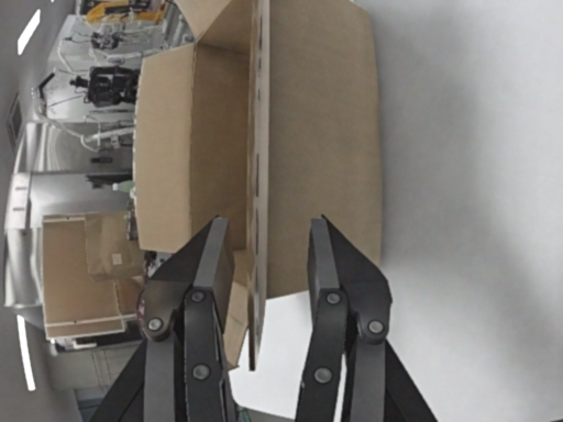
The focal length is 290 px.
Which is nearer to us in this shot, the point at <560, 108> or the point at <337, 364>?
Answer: It's the point at <337, 364>.
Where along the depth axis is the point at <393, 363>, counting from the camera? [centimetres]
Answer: About 6.8 cm.
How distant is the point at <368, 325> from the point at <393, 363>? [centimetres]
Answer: Somewhere around 1.3 cm.
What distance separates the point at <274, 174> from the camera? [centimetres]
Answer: It's 15.5 cm away.
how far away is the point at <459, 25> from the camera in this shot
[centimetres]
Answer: About 14.2 cm from the camera.
